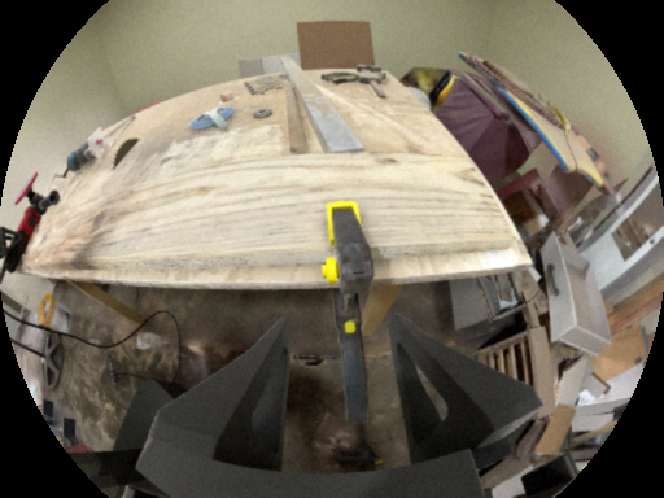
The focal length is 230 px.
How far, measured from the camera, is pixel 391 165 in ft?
0.824

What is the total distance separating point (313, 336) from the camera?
1050 millimetres

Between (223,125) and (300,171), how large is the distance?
0.838ft

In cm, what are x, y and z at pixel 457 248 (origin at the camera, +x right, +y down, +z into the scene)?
(11.9, -0.1, 19.7)

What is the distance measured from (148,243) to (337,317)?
0.717ft

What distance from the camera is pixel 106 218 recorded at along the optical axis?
22.3 centimetres

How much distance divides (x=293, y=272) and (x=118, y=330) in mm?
1675

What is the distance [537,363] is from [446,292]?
677 mm

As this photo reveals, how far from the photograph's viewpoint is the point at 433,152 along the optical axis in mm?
310

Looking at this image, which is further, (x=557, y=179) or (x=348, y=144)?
(x=557, y=179)

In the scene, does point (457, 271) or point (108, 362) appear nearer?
point (457, 271)

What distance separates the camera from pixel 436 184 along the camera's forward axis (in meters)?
0.233

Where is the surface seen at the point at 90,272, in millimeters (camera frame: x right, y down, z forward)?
(-342, 34, 195)

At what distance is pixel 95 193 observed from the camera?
11.91 inches

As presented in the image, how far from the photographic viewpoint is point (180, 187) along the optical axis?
0.798ft

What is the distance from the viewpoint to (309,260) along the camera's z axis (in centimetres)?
19.8

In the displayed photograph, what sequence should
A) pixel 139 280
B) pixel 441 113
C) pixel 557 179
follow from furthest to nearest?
pixel 557 179, pixel 441 113, pixel 139 280
